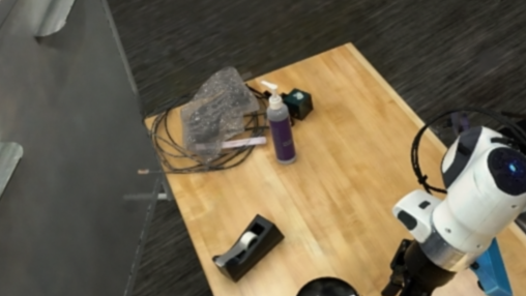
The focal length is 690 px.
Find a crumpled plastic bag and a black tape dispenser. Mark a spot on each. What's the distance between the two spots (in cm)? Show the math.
Crumpled plastic bag: at (208, 124), depth ≈ 163.4 cm
Black tape dispenser: at (266, 234), depth ≈ 137.6 cm
Difference across the image ≈ 25.2 cm
Depth difference = 163.4 - 137.6 = 25.8 cm
Straight-line distance = √(difference across the image² + depth difference²) = √(25.2² + 25.8²) = 36.1 cm
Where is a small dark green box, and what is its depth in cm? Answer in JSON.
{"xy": [305, 106], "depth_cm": 166.8}
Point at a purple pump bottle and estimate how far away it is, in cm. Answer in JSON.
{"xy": [283, 144], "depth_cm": 153.5}
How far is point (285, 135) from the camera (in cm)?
151.8
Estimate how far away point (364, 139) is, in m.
1.592
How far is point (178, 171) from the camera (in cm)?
163.2
